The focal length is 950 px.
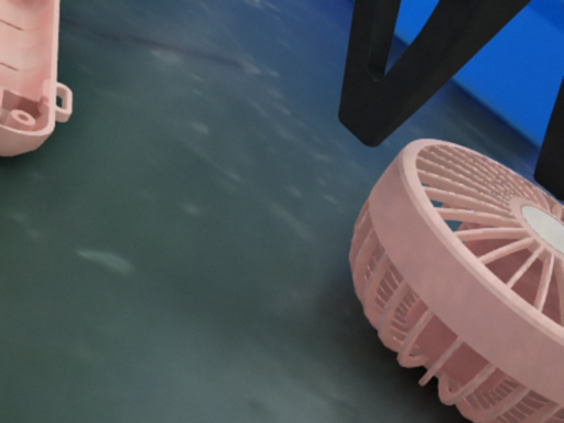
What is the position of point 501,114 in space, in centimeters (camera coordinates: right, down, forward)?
(11.7, -5.2, 50.3)

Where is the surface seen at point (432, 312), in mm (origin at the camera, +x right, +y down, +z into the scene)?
(35, 23, 219)

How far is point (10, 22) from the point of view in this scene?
273mm

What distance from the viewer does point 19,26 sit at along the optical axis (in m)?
0.274

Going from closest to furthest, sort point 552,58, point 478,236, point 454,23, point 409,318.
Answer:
point 454,23 < point 478,236 < point 409,318 < point 552,58

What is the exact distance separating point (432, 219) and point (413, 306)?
4.9cm

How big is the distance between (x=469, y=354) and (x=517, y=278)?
3.8cm

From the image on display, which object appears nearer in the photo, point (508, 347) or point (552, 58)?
point (508, 347)

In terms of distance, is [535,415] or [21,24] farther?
[21,24]

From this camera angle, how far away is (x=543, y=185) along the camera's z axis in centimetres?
30.0

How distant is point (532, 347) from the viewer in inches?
8.29

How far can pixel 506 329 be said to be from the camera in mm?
211

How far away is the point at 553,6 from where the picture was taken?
476 mm

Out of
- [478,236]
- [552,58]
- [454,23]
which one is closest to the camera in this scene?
[454,23]

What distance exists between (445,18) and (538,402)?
0.377 ft

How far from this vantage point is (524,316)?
8.23 inches

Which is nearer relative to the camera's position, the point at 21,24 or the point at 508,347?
the point at 508,347

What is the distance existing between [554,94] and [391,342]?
287 mm

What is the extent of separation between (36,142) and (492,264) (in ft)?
0.380

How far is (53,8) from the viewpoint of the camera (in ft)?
0.905

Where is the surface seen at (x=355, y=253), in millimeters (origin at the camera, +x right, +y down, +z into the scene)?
(19, 11, 251)

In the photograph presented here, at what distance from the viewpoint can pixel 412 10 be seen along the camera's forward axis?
50.7cm
